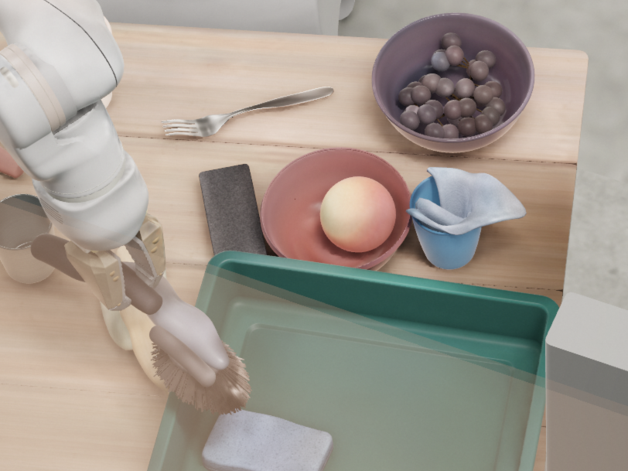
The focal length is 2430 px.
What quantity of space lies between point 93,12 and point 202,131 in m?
0.485

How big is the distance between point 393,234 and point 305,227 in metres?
0.089

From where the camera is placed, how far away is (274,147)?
2464 mm

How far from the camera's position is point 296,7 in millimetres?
2869

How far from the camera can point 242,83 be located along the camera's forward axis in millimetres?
2514

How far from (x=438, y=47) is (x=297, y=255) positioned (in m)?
0.277

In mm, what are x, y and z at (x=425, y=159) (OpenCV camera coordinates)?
(112, -76, 2440)

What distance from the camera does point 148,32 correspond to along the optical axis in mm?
2562

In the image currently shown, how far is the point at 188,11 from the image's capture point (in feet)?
9.437

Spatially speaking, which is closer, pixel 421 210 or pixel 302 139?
pixel 421 210

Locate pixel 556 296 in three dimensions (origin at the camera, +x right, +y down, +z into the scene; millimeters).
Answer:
(234, 59, 2337)

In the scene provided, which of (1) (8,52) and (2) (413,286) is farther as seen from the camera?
(2) (413,286)

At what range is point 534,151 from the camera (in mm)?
2435

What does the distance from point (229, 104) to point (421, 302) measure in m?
0.344

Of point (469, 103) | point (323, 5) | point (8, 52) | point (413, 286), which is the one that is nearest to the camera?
point (8, 52)

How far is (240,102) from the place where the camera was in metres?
2.500

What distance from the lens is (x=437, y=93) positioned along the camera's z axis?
2.442 metres

